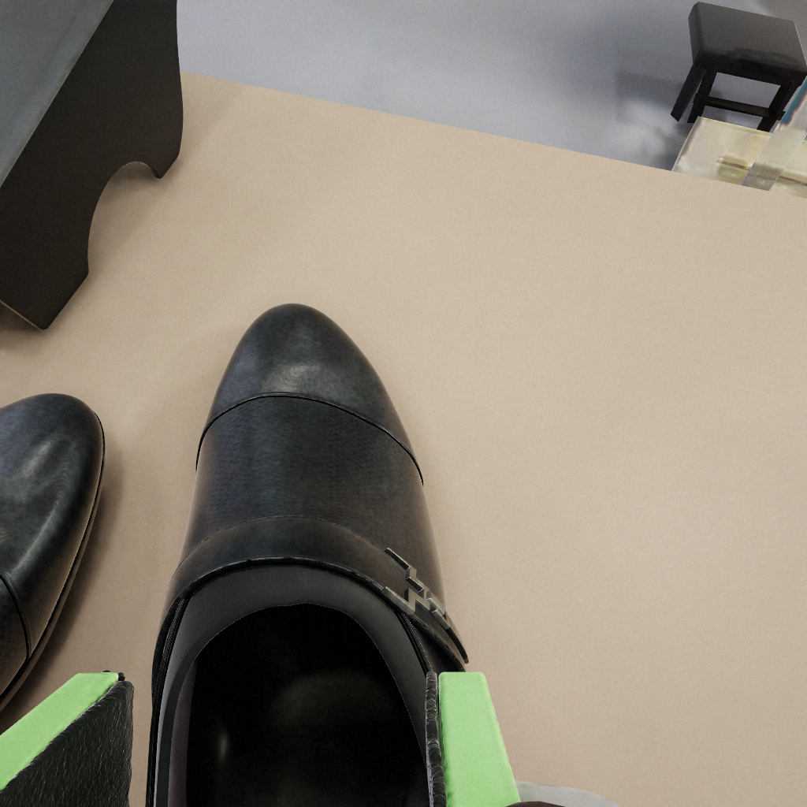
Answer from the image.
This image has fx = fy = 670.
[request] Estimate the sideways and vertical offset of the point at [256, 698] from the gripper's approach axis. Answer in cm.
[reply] 2.8 cm left, 4.0 cm down
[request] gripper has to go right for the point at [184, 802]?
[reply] No
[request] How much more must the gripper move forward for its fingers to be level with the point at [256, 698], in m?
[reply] 0.108 m
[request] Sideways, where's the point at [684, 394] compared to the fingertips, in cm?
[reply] 15.8 cm right
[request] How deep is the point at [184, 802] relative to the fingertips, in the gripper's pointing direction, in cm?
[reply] 7.5 cm
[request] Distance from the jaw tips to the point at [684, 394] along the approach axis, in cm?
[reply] 23.0 cm
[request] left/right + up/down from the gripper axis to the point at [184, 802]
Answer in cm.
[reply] 4.0 cm left, 5.3 cm down
